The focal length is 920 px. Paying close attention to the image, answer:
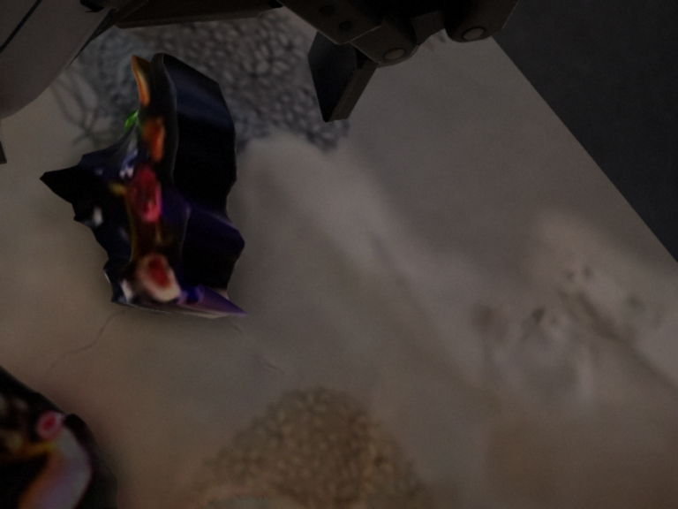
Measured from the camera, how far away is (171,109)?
0.993ft

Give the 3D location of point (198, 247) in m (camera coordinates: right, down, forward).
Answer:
(-0.046, -0.002, 0.301)

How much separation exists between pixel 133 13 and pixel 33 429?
0.16 metres

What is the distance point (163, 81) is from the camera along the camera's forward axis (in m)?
0.30

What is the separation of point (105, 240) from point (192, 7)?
6.54 inches

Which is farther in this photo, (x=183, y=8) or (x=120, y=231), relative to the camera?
(x=120, y=231)

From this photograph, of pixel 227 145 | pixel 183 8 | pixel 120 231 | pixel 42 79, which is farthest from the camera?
pixel 120 231

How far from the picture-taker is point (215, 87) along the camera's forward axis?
30.8 cm

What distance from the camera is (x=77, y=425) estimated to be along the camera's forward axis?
0.942 feet

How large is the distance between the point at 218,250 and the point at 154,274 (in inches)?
1.10

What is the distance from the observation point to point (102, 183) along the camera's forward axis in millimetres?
331

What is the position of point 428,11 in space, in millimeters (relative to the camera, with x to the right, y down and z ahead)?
(21, -56, 212)

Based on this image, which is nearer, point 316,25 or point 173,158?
point 316,25

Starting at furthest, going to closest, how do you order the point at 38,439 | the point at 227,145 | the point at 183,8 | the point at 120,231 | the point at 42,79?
the point at 120,231 > the point at 227,145 > the point at 38,439 > the point at 183,8 > the point at 42,79

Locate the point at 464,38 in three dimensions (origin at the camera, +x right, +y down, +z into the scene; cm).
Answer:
(3.0, -5.1, 21.6)

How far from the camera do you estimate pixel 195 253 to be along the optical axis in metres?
0.30

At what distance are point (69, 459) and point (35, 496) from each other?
0.75 inches

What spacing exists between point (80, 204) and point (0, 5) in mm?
301

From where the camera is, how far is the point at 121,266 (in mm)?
324

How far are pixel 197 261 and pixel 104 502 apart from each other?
0.267 ft

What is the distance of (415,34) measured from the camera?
21.6 cm

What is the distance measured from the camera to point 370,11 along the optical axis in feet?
0.62

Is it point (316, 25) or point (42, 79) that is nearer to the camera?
point (42, 79)
